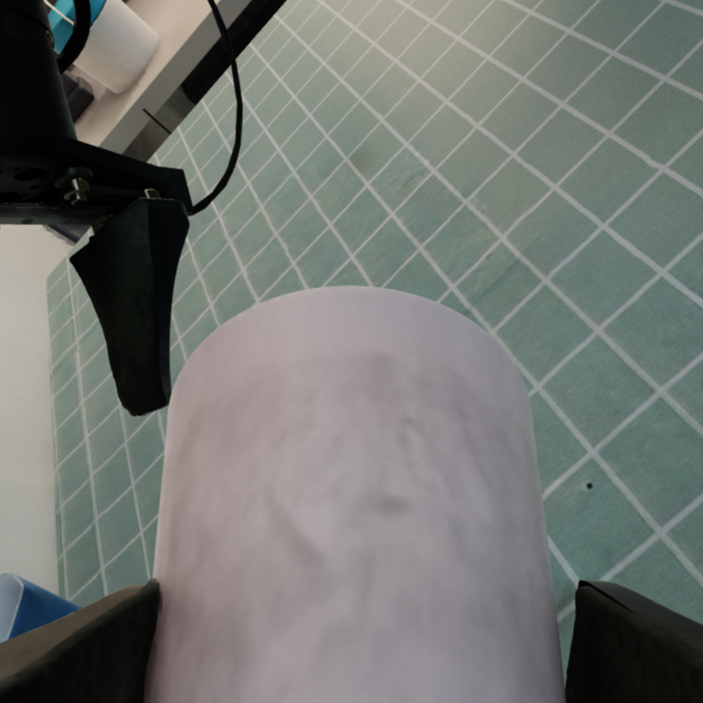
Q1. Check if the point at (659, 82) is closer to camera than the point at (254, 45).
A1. Yes.

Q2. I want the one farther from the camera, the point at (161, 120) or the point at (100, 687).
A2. point at (161, 120)

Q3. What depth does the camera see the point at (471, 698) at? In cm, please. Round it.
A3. 9

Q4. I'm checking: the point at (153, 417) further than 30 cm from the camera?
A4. Yes.

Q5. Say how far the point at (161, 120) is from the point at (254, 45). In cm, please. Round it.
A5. 121

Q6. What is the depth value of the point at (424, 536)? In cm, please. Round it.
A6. 11

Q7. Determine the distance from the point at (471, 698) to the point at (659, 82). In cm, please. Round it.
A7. 41

